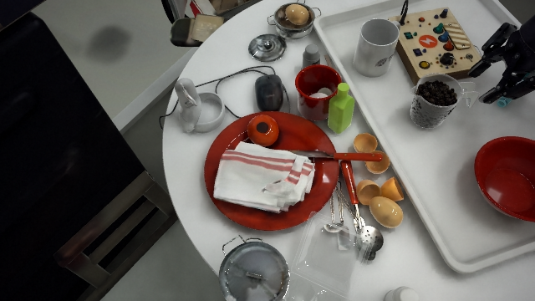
- How wide is the red toy tomato at pixel (x=265, y=124), so I know how far to open the claw? I need it in inches. Digits only.
= 2.4
- Depth to the jug at pixel (x=429, y=115), please. I need it in inches. Digits only.
= 29.1
- Give me the direct distance from the red toy tomato at pixel (x=265, y=124) to the jug at pixel (x=429, y=115). I need it in inches. Digits only.
= 12.4
- The white controller at pixel (x=188, y=118) or the steel pot lid at pixel (x=262, y=281), farther from camera?
= white controller
